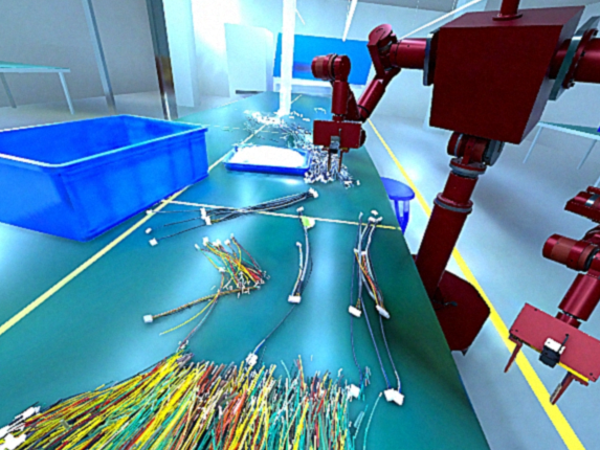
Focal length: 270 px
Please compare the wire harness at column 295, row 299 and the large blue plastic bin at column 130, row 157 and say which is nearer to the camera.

the wire harness

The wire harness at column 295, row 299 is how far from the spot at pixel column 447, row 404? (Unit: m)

approximately 0.264 meters

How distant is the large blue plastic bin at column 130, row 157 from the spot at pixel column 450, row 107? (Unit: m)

approximately 0.939 meters

